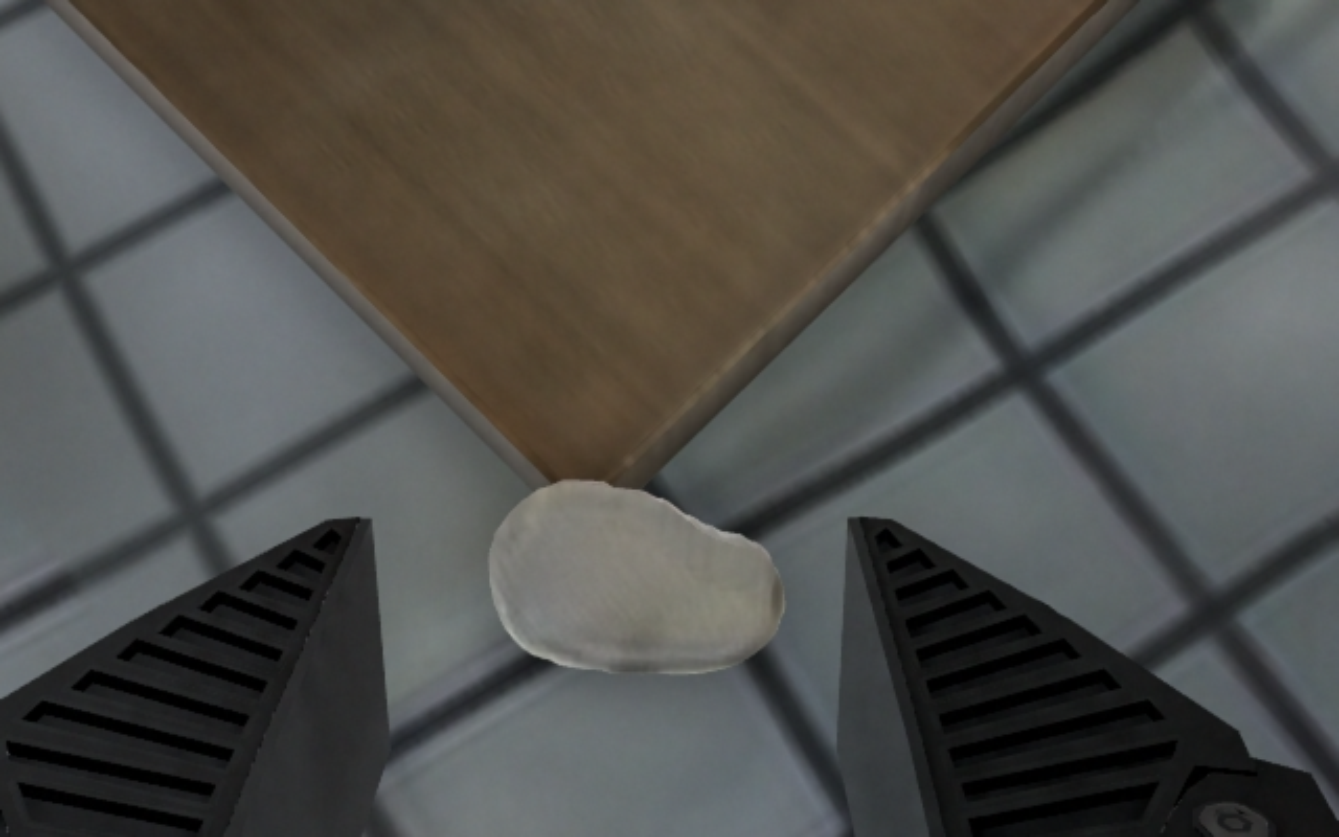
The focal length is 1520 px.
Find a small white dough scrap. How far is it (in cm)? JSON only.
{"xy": [641, 589], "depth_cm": 16.9}
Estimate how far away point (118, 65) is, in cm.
19.6
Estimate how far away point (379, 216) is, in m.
0.18
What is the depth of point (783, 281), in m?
0.18
